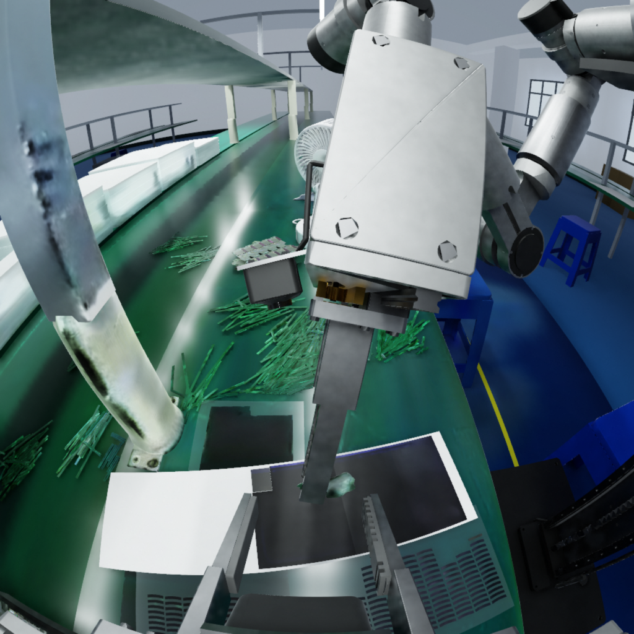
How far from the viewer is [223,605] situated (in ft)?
0.25

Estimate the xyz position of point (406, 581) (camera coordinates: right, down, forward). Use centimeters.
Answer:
(2.9, 8.6, 7.9)

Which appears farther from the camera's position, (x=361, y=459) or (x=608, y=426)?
(x=608, y=426)

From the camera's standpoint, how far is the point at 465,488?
0.27 meters

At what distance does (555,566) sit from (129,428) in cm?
81.7

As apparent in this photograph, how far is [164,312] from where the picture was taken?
519 millimetres

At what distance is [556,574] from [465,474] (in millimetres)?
522

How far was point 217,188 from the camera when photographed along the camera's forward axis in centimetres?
110.5

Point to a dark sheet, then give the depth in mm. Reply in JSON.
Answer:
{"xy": [265, 441], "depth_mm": 325}

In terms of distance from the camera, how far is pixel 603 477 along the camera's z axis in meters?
0.54

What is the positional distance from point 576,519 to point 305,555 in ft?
2.04

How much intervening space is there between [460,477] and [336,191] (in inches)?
12.60

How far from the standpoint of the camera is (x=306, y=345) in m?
0.44

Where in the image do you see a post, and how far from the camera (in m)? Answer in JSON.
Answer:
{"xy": [28, 102], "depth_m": 0.109}

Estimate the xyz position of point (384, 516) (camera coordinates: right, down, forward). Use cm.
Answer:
(3.0, 8.7, 12.2)

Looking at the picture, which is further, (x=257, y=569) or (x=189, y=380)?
(x=189, y=380)

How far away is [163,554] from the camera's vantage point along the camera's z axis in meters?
0.22

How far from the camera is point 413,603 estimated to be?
69 mm

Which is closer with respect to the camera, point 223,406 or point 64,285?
point 64,285
